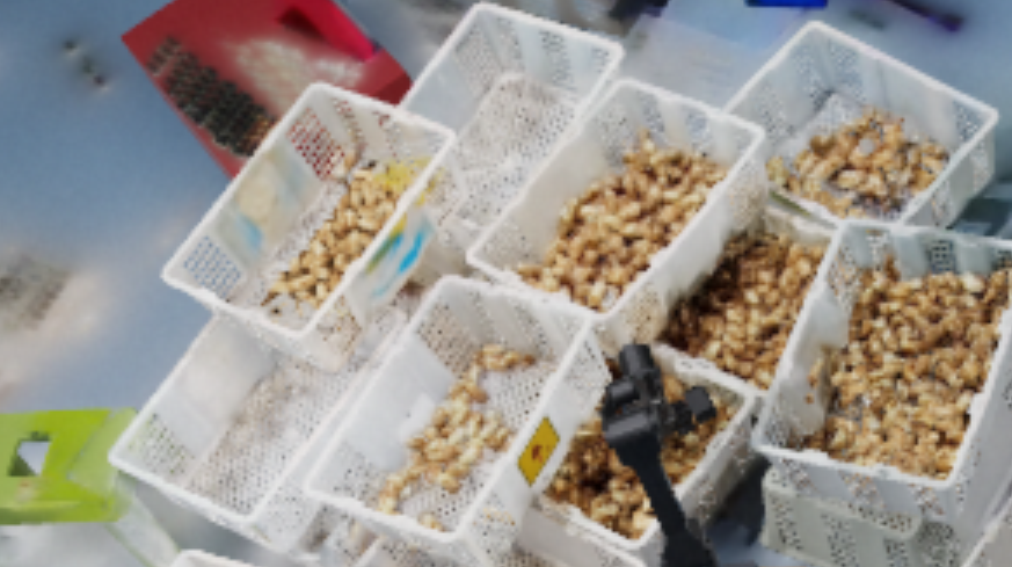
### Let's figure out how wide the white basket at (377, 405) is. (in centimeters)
37 cm

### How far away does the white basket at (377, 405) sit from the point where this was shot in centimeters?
370 cm

